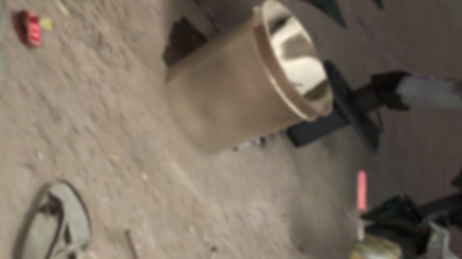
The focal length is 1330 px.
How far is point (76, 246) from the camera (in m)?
2.009
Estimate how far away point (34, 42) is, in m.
2.267
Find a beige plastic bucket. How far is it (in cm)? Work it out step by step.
Pixel: (245, 64)
Endpoints: (220, 33), (270, 132)
Size in pixels = √((270 - 220)² + (132 - 33)²) = 111 px
True size ≈ 21.8 cm
Depth = focal length · true size / size in pixels = 1330 · 21.8 / 111 = 261.2 cm
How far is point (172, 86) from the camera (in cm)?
266.3
